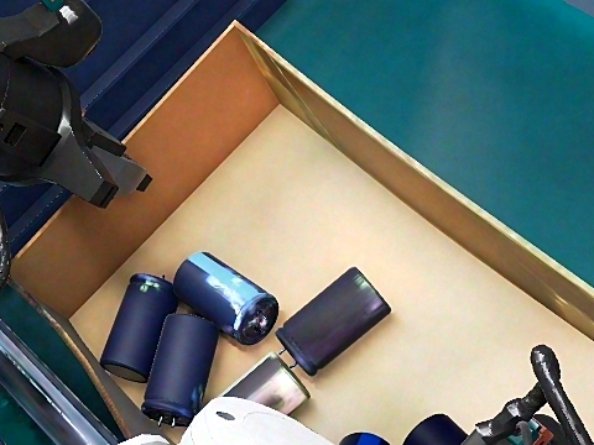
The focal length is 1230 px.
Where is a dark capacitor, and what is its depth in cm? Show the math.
Pixel: (314, 323)
Opposite edges: (291, 355), (374, 286)
Apparent size = √((374 − 291)² + (355 − 286)²) = 108 px
Physical size ≈ 6.2 cm
Distance from the camera = focal length × physical size ÷ apparent size = 1230 × 6.2 ÷ 108 = 70.6 cm
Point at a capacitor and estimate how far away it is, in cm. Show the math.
Pixel: (181, 373)
Opposite edges: (166, 423), (195, 315)
Apparent size = √((195 − 166)² + (423 − 315)²) = 112 px
Physical size ≈ 6.9 cm
Distance from the camera = focal length × physical size ÷ apparent size = 1230 × 6.9 ÷ 112 = 75.8 cm
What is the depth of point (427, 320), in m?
0.71
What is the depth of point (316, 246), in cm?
77.2
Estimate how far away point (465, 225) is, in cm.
67.8
